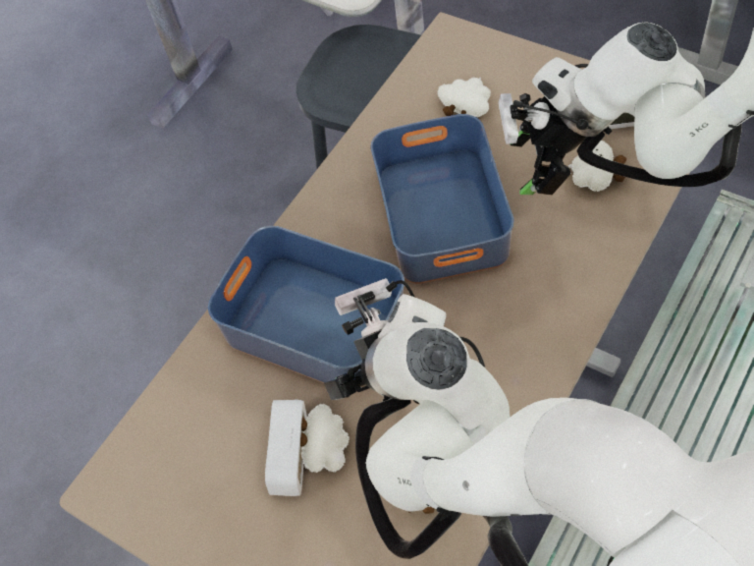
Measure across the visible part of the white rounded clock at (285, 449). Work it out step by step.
Real size ≈ 14.0 cm
Edge pixels: (282, 495), (289, 399)
Size in the image = √((289 − 282)² + (495 − 399)²) = 96 px
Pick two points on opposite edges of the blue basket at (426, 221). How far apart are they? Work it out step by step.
Real size ≈ 21.5 cm
Edge pixels: (386, 211), (501, 184)
Size in the image = √((501 − 386)² + (211 − 184)²) = 118 px
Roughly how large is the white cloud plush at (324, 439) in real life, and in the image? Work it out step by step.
Real size ≈ 9.8 cm
Edge pixels: (324, 404), (324, 467)
Size in the image = 467 − 404 = 63 px
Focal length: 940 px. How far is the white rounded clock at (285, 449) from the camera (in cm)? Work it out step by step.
Depth = focal length × real size ÷ size in the image = 940 × 14.0 ÷ 96 = 137.1 cm
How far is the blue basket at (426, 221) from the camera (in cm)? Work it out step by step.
Depth = focal length × real size ÷ size in the image = 940 × 21.5 ÷ 118 = 171.3 cm
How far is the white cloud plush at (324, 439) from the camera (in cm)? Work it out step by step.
Depth = focal length × real size ÷ size in the image = 940 × 9.8 ÷ 63 = 146.2 cm
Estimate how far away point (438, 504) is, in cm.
98.2
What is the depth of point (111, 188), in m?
2.930
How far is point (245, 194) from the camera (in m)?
2.861
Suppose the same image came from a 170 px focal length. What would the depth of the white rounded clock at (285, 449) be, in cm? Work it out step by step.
Depth = focal length × real size ÷ size in the image = 170 × 14.0 ÷ 96 = 24.8 cm
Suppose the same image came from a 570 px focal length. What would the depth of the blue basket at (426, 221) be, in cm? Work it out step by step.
Depth = focal length × real size ÷ size in the image = 570 × 21.5 ÷ 118 = 103.9 cm
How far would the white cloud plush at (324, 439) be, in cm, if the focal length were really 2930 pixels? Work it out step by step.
Depth = focal length × real size ÷ size in the image = 2930 × 9.8 ÷ 63 = 455.8 cm
